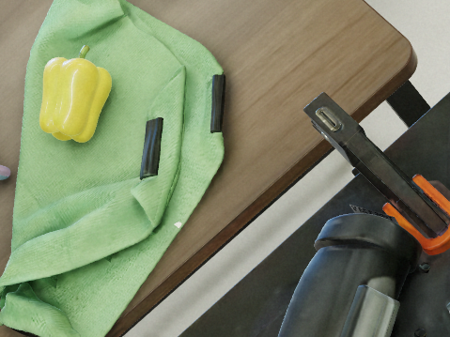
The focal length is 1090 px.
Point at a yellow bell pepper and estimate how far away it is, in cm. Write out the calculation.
Position in the image: (88, 91)
Edges: (43, 90), (107, 96)
Span in the image = √((107 - 43)² + (96 - 90)²) = 64 px
Actual span ≈ 4.8 cm
Distance = focal length · actual span / span in the image = 1090 · 4.8 / 64 = 81.8 cm
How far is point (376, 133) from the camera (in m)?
1.521
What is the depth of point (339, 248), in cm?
54.5
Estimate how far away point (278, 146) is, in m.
0.742
